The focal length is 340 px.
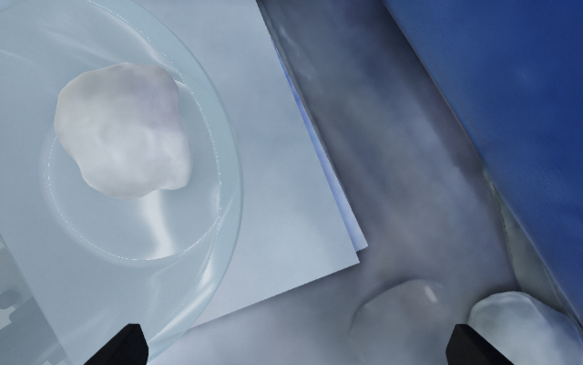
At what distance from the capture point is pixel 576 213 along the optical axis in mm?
186

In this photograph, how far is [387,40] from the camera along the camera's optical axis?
26.2 centimetres

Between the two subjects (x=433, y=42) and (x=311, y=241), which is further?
(x=311, y=241)

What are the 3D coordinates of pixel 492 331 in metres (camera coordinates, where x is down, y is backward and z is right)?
(0.115, -0.261, 0.155)

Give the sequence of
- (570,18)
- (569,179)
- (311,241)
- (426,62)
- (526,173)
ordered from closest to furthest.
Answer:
(570,18) < (569,179) < (526,173) < (426,62) < (311,241)

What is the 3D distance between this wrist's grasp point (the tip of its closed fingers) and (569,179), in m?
0.165

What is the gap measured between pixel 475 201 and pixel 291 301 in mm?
171

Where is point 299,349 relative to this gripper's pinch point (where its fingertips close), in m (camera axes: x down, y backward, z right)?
(0.095, -0.186, 0.005)

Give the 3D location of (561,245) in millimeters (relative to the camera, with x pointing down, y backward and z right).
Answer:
(42, -222, 177)

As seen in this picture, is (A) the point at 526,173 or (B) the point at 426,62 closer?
(A) the point at 526,173

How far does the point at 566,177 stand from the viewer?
0.572ft

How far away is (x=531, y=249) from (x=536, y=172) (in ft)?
0.383

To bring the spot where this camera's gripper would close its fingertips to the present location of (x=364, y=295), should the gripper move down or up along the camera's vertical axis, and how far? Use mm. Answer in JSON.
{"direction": "down", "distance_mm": 49}

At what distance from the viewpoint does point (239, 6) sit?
25.0 cm

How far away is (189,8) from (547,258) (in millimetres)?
325

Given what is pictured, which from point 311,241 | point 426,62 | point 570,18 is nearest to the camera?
point 570,18

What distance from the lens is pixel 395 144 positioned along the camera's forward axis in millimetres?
270

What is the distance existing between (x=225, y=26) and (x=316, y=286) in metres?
0.215

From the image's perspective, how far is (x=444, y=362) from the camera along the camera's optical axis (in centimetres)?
28.9

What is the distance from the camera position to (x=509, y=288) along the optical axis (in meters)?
0.284

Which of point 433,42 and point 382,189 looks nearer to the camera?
point 433,42

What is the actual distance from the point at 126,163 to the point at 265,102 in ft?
0.350

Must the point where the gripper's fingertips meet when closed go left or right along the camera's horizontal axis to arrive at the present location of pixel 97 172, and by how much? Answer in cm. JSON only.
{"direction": "left", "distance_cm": 12.7}

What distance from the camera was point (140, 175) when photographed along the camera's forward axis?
225 millimetres

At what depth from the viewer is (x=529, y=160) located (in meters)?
0.195

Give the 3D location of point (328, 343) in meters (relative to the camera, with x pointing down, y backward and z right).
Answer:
(0.135, -0.284, 0.031)

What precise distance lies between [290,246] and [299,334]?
0.255ft
